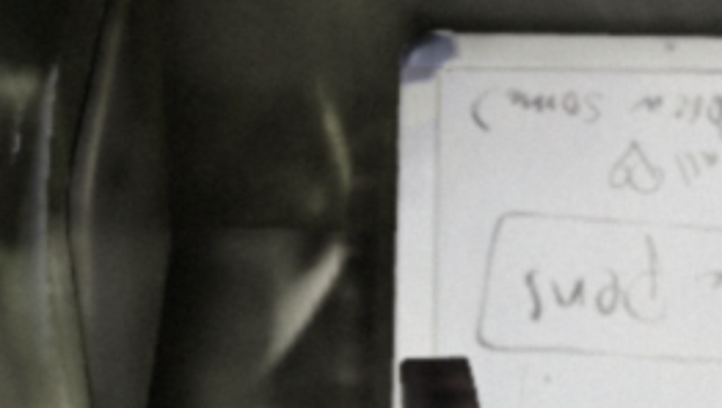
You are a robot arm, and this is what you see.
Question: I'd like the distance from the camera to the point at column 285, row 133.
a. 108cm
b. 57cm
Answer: b

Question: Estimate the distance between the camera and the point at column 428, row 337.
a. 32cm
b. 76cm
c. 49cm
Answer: c

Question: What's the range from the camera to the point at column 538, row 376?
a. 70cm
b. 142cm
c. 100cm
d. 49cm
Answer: d

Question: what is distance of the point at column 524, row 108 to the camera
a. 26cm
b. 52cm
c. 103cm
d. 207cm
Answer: b

